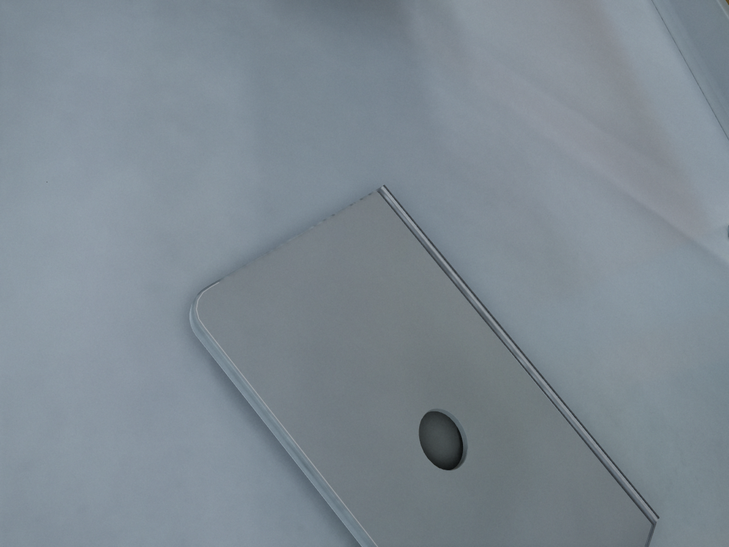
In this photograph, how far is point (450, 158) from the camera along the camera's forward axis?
0.266 m

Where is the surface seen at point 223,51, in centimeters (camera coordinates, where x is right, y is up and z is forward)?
(-6.6, 10.3, 22.4)

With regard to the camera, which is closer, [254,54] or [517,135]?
[254,54]

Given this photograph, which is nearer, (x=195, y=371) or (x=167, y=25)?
(x=195, y=371)

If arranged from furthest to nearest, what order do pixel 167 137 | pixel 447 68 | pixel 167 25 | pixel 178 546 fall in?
pixel 447 68, pixel 167 25, pixel 167 137, pixel 178 546

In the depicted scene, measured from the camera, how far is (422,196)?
24.3 centimetres

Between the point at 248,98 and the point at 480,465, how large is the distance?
18.1 cm

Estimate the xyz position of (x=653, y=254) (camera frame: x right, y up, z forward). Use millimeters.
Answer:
(193, 12, 321)

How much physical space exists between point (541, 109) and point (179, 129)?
0.249 meters

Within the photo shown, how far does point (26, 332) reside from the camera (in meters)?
0.142

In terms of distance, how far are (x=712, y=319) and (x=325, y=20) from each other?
12.23 inches

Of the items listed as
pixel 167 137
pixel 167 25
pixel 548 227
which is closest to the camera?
pixel 167 137

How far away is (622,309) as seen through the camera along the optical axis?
28.0 cm

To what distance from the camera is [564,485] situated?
0.179 metres

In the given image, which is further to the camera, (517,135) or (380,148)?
(517,135)

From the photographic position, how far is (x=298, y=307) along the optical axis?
160 millimetres

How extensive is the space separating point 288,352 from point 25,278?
84mm

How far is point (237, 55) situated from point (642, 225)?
28.0 cm

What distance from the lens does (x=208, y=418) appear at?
15.5 centimetres

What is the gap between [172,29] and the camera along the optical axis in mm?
216

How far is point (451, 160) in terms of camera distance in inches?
10.46

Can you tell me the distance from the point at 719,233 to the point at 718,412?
167 millimetres

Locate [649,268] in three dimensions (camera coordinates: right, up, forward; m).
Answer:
(0.185, 0.003, 0.311)
